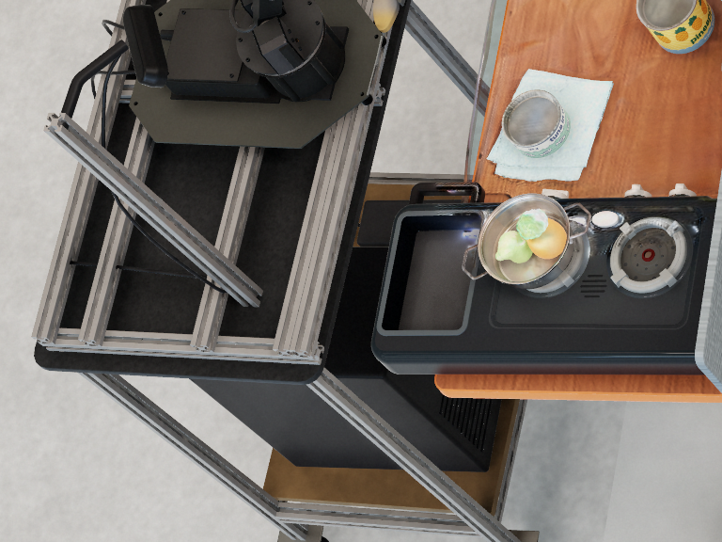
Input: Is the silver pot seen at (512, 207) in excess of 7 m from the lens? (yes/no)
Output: No
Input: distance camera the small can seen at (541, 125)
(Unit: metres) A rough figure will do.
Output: About 3.7 m
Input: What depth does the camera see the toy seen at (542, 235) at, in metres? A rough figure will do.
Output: About 3.5 m
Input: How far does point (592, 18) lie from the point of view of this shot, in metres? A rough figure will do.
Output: About 3.7 m
